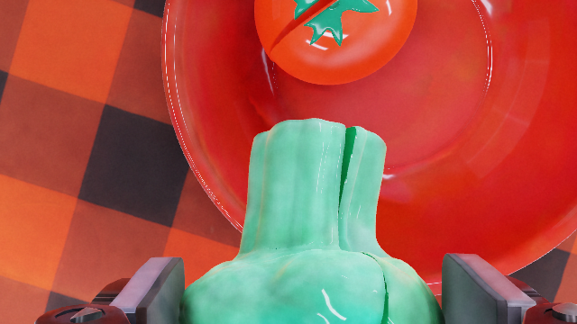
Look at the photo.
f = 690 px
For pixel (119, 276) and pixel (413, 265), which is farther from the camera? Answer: pixel (119, 276)
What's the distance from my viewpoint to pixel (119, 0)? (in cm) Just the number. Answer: 27.3
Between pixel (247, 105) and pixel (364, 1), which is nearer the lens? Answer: pixel (364, 1)
